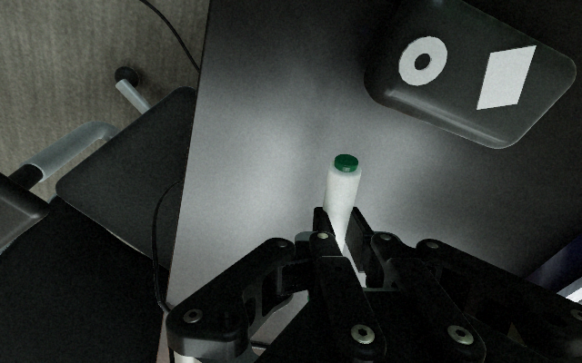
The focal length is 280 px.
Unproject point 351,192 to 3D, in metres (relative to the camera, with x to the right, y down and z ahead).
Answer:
(0.031, 0.006, 0.148)

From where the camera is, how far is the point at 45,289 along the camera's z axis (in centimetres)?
61.0

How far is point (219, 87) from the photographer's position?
175 mm

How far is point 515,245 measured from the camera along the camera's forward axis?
0.874 ft

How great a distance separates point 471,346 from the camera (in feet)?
0.226

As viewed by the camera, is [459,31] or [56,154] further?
[56,154]

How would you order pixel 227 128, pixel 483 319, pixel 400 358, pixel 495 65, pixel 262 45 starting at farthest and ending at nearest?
pixel 227 128, pixel 262 45, pixel 495 65, pixel 483 319, pixel 400 358

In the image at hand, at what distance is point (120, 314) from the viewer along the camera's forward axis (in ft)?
2.368

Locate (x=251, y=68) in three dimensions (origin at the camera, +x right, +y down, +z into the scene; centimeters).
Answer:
(-2.3, -6.7, 16.8)

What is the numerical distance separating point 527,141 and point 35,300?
0.844m

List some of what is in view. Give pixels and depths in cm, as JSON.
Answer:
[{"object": "marker", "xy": [343, 192], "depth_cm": 14.7}, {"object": "black rounded box", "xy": [495, 73], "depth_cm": 13.8}]

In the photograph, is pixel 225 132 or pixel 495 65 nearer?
pixel 495 65

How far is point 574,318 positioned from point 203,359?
0.108 meters

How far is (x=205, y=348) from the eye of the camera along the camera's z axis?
7.6 centimetres

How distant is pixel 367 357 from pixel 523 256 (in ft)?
0.974

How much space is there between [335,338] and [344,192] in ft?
0.269

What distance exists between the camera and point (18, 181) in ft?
1.502

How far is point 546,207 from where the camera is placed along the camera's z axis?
0.780ft
